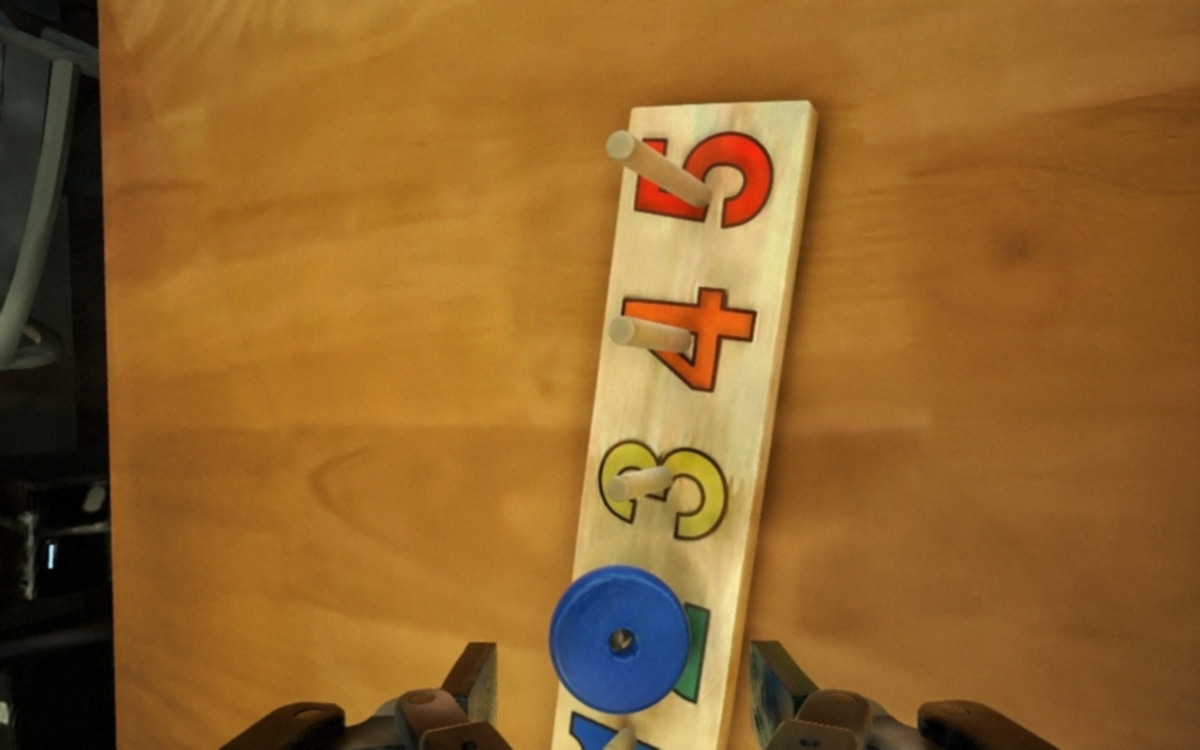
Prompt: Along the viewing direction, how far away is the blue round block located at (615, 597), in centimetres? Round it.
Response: 19 centimetres.

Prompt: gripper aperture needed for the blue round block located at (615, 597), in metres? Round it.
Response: 0.04 metres.

